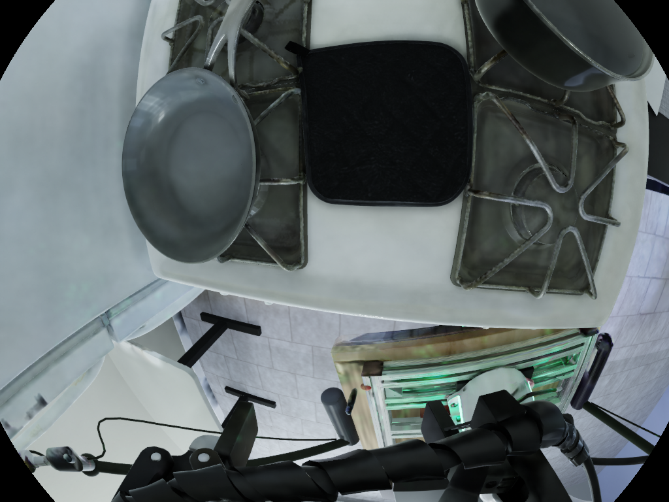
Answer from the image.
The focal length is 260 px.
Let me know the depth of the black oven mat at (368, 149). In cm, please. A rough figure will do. I'd say 25 cm.
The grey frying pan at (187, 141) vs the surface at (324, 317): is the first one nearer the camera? yes
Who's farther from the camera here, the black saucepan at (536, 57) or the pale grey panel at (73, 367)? Farther: the pale grey panel
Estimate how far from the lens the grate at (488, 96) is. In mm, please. Depth: 178 mm.
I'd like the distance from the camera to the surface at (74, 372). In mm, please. Around 221 mm.
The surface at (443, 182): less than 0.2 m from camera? no
